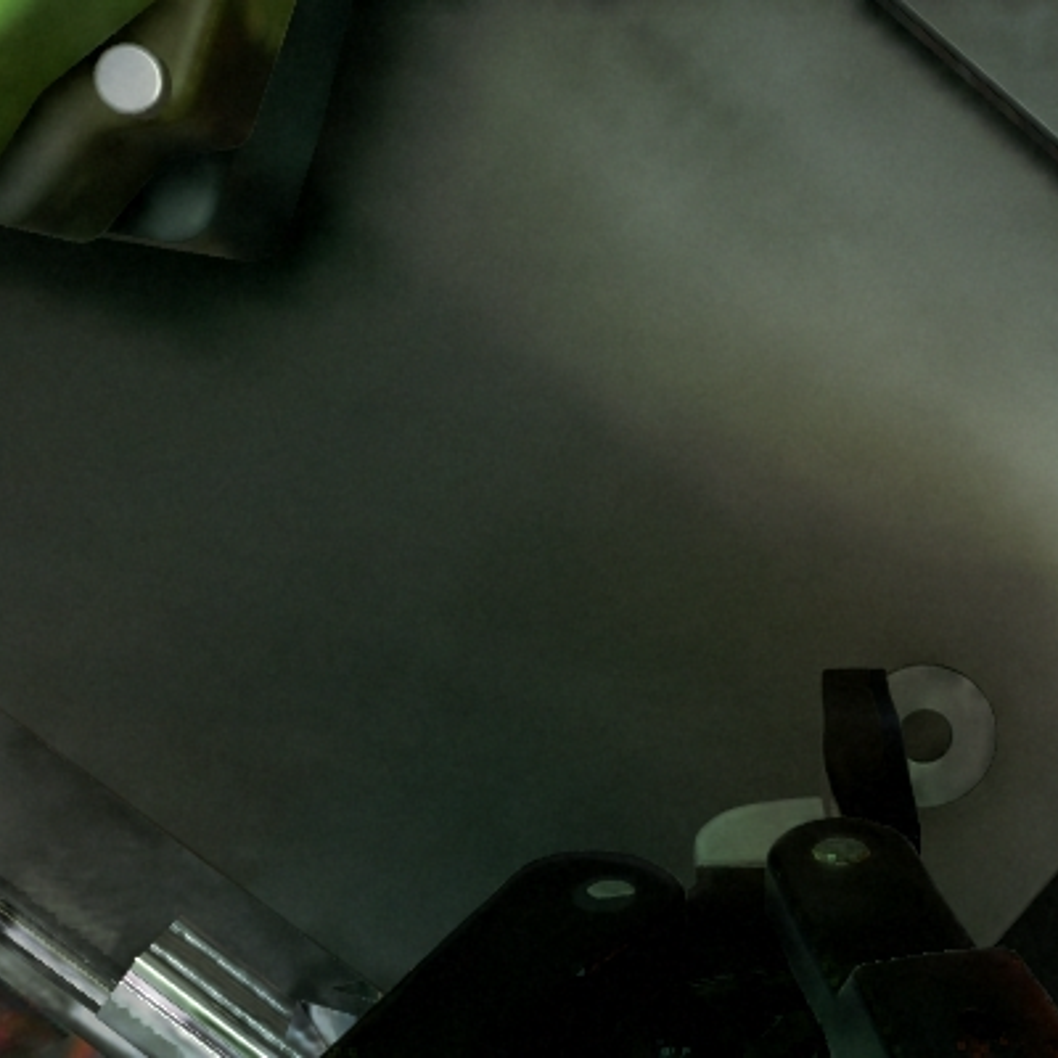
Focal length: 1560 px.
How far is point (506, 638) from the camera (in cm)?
21.1
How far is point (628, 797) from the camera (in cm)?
21.3
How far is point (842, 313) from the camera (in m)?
0.21
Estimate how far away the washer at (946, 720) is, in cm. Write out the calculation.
Real size ≈ 1.8 cm
Edges: (933, 664), (964, 795)
Size in pixels = √((964 − 933)² + (795 − 664)²) = 135 px
Depth = focal length × real size ÷ size in pixels = 1560 × 1.8 ÷ 135 = 20.8 cm
